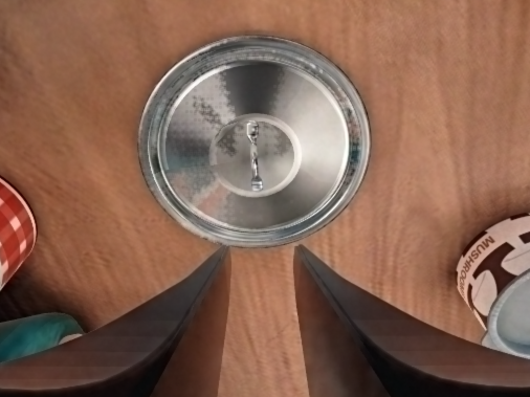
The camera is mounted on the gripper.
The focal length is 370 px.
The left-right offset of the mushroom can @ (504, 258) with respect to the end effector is 10.9 cm to the right.
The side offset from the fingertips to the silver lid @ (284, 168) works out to 1.0 cm to the right.
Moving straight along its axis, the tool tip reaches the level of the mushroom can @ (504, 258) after 2.4 cm.
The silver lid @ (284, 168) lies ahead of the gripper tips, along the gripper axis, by 4.6 cm.
